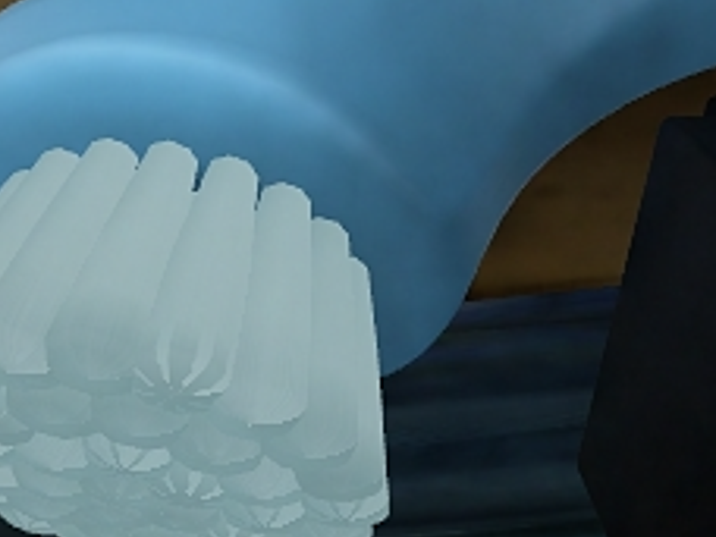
Input: What's the range from the camera to point (676, 14)? Use centimetres.
Output: 6.9 centimeters
Input: From the camera, how far is the light blue brush seen at (86, 205)? Use centimetres.
Output: 5.3 centimeters
Input: Which one is less deep in the scene, point (1, 252) or point (551, 350)?
Output: point (1, 252)
Input: Point (664, 397) — depth? Use centimetres.
Output: 5.9 centimeters
Input: Is point (303, 519) in excess of 10 centimeters from the lens? (yes/no)
Output: no
